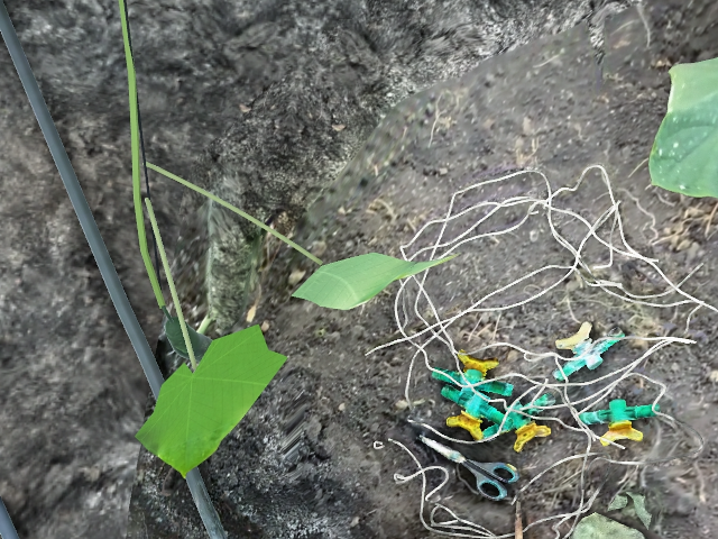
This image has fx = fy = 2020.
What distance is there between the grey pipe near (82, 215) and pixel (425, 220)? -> 0.44 metres
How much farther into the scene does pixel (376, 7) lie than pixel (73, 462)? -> 0.36 metres
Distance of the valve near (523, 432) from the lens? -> 2.46 metres
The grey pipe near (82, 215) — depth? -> 2.50 metres
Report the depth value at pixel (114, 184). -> 2.55 metres
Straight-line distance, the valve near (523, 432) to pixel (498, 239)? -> 0.27 metres
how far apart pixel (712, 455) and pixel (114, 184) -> 0.81 metres
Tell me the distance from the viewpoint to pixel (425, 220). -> 2.60 metres
